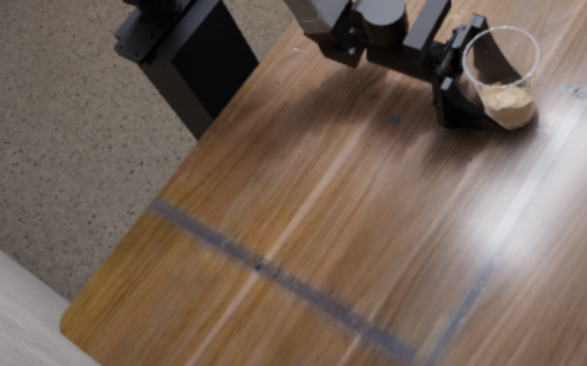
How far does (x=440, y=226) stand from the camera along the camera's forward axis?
1135 mm

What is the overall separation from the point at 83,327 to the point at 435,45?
24.26 inches

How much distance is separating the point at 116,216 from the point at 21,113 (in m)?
0.563

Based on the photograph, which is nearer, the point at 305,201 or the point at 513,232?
the point at 513,232

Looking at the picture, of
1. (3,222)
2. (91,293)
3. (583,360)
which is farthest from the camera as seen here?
(3,222)

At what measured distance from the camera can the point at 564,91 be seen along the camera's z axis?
3.844 ft

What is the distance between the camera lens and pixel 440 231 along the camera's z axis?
3.715 ft

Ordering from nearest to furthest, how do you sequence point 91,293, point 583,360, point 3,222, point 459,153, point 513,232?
point 583,360 < point 513,232 < point 459,153 < point 91,293 < point 3,222

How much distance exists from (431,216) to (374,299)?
133 mm

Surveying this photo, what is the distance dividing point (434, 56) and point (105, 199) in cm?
151.1

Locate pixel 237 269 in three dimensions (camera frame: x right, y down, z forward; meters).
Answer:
(-0.076, 0.117, 1.201)

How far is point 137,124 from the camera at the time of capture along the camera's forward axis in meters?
2.560

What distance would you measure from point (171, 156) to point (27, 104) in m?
0.586

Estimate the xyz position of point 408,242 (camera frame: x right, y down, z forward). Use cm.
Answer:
(14.8, 7.7, 113.9)

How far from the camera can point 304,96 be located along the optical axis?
4.282 feet

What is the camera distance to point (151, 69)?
5.064 feet

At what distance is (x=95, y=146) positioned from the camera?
2.571 metres

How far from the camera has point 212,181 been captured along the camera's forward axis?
4.214ft

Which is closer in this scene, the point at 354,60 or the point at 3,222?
the point at 354,60

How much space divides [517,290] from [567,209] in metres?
0.124

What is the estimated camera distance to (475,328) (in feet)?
3.469

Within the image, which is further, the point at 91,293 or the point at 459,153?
the point at 91,293

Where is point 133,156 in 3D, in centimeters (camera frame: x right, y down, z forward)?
(-45.3, -7.5, 250.7)
